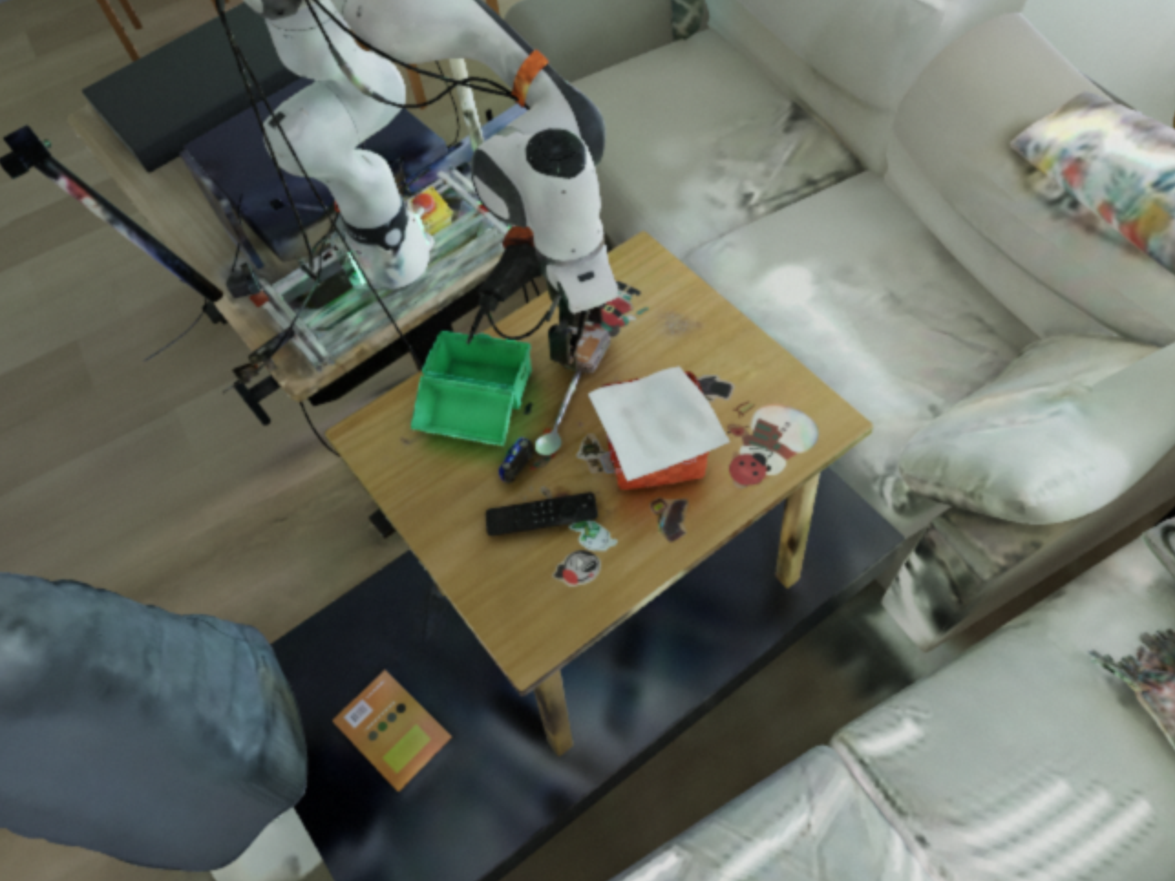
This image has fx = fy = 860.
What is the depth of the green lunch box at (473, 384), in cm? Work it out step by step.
Actual span: about 16.0 cm
Edge pixels: (462, 438), (484, 332)
Apparent span = sqrt((484 - 462)^2 + (438 - 332)^2) = 108 px
Distance = focal length * actual span / apparent span = 860 * 16.0 / 108 = 127.4 cm
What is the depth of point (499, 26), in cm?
104.5
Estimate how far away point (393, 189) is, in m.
1.54
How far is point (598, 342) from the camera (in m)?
1.27
